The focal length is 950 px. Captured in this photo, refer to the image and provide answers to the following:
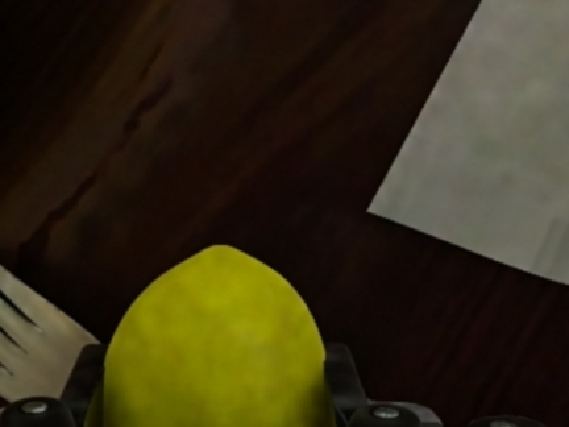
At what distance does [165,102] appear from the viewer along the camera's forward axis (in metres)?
0.248

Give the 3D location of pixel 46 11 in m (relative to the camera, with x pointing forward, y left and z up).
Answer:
(0.256, 0.065, 0.055)

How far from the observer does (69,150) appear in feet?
0.818

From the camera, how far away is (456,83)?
238 mm

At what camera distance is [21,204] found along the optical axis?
249 millimetres

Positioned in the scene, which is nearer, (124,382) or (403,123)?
(124,382)

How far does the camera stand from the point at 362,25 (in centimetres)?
24.4

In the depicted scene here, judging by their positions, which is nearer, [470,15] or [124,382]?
[124,382]

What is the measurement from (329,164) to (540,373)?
7.1 cm

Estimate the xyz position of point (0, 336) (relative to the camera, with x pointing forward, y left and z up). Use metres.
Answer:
(0.231, 0.069, -0.030)

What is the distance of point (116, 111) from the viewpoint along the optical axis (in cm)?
24.9

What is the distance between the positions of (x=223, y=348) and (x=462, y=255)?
0.268ft

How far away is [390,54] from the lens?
24.3 cm

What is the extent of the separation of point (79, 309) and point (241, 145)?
0.059m

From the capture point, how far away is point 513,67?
0.777 ft

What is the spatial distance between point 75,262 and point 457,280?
3.80 inches

